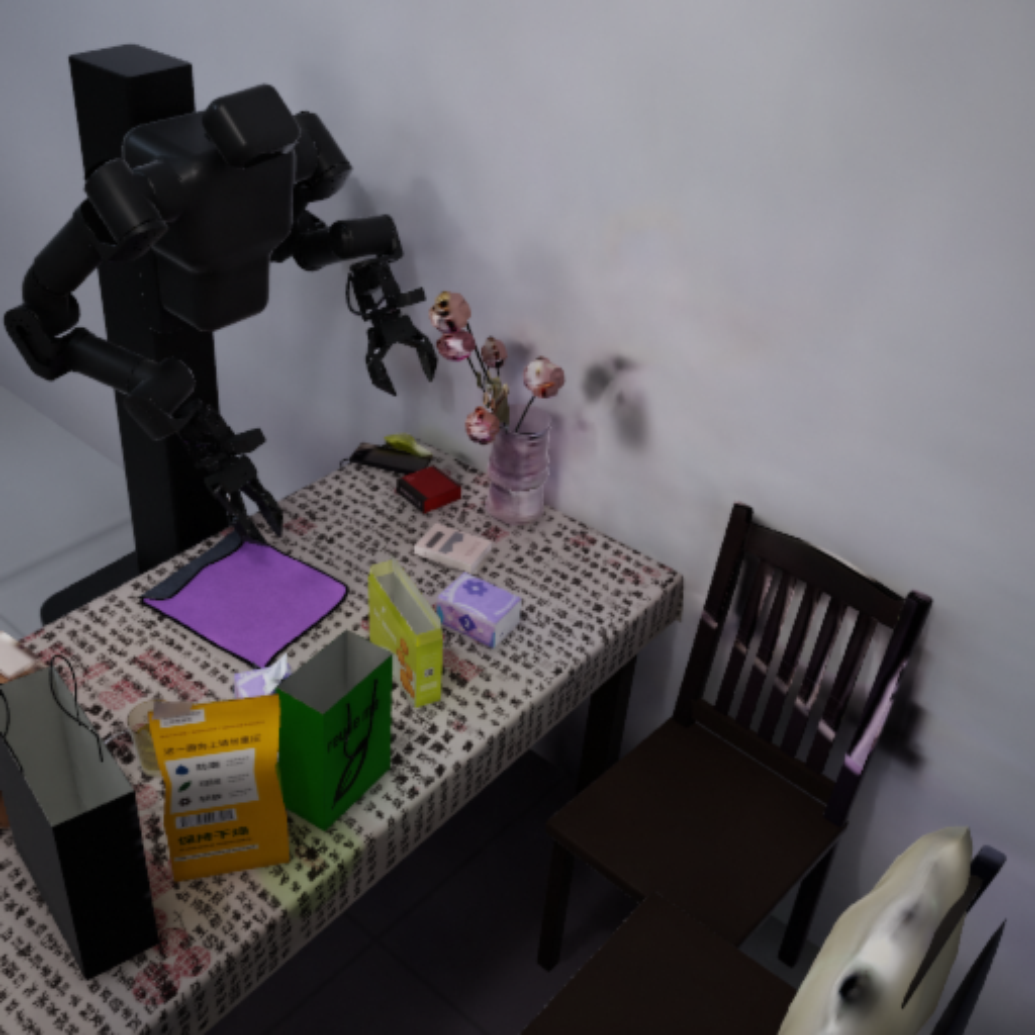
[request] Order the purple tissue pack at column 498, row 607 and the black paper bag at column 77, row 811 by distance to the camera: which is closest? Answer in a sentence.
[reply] Of the purple tissue pack at column 498, row 607 and the black paper bag at column 77, row 811, nearest the camera position is the black paper bag.
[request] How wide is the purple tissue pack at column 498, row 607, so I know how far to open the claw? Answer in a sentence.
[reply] The width across the purple tissue pack at column 498, row 607 works out to 0.11 meters.
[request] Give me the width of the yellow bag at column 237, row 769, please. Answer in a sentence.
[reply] Width-wise, the yellow bag at column 237, row 769 comes in at 0.15 meters.
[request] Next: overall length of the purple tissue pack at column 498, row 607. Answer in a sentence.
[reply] The maximum extent of the purple tissue pack at column 498, row 607 is roughly 0.15 meters.
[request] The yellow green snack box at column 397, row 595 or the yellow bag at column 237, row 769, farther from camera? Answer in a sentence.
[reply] Comparing the yellow bag at column 237, row 769 and the yellow green snack box at column 397, row 595, the more distant object is the yellow green snack box.
